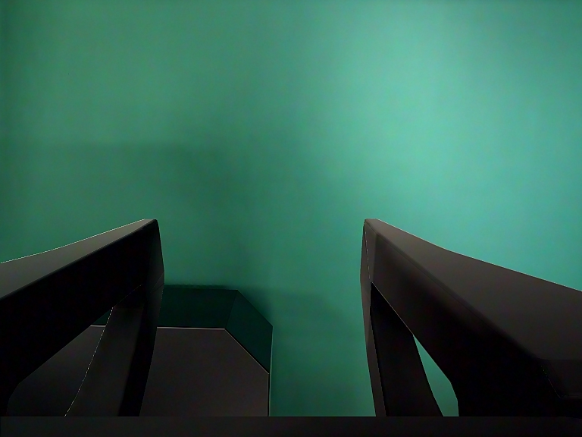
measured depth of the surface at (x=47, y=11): 98.2 cm
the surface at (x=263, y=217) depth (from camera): 103.0 cm
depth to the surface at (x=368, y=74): 100.1 cm
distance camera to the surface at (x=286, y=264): 104.1 cm
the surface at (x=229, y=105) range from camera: 100.5 cm
